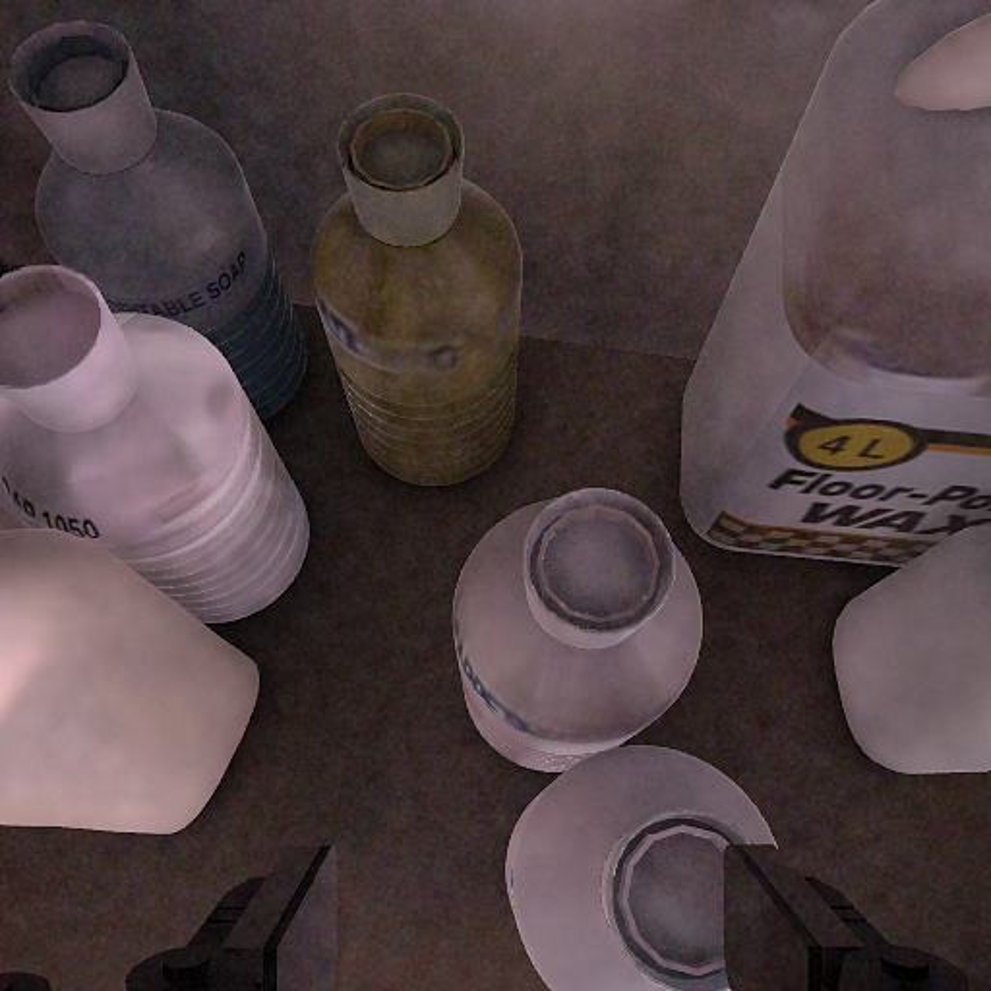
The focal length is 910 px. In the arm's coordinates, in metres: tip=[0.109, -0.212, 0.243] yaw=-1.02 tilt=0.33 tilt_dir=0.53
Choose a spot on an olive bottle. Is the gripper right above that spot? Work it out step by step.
Olive bottle: at (453, 306)
Going straight down, the gripper lands at: (503, 862)
Error right in the image ≈ -0.020 m
Error up in the image ≈ 0.198 m
Image right, in the arm's axes = (cos(yaw), sin(yaw)) = (cos(-1.02), sin(-1.02)) = (0.523, -0.852)
Image up, in the arm's axes = (-sin(yaw), cos(yaw)) = (0.852, 0.523)
Move = error right · image right + error up · image up = -0.020 · (0.523, -0.852) + 0.198 · (0.852, 0.523) = (0.158, 0.121) m
New position = tip + move = (0.109, -0.212) + (0.158, 0.121) = (0.267, -0.091) m
Length of the move = √(0.158² + 0.121²) = 0.199 m
Lined up (within 0.02 m)? 0.199 ≥ 0.02, so no
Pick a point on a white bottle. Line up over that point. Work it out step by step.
White bottle: at (88, 386)
Going straight down, the gripper lands at: (503, 862)
Error right in the image ≈ -0.130 m
Error up in the image ≈ 0.141 m
Image right, in the arm's axes = (cos(yaw), sin(yaw)) = (cos(-1.02), sin(-1.02)) = (0.523, -0.852)
Image up, in the arm's axes = (-sin(yaw), cos(yaw)) = (0.852, 0.523)
Move = error right · image right + error up · image up = -0.130 · (0.523, -0.852) + 0.141 · (0.852, 0.523) = (0.052, 0.185) m
New position = tip + move = (0.109, -0.212) + (0.052, 0.185) = (0.161, -0.027) m
Length of the move = √(0.052² + 0.185²) = 0.192 m
Lined up before the move (within 0.02 m)? 0.192 ≥ 0.02, so no
